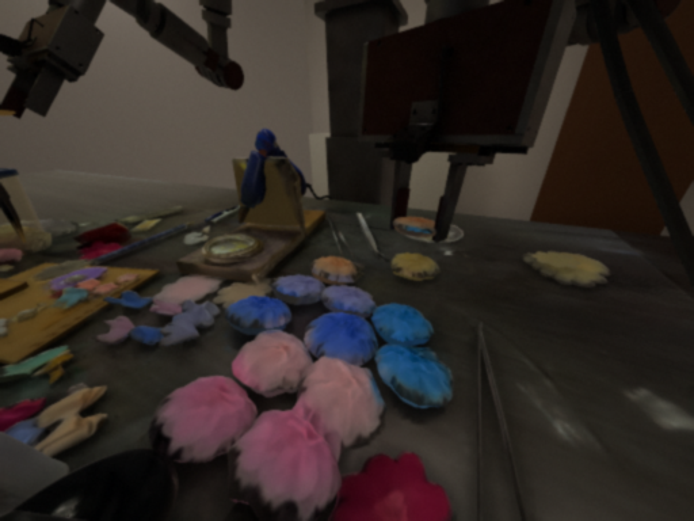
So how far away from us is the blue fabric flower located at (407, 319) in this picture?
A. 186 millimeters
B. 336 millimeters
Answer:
A
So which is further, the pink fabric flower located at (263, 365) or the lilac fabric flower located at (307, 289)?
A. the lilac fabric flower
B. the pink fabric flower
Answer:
A
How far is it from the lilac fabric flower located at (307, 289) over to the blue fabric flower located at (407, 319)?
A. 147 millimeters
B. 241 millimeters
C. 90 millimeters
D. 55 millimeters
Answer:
C
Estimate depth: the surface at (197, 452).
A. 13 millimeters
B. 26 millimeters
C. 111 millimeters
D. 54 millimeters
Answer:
C
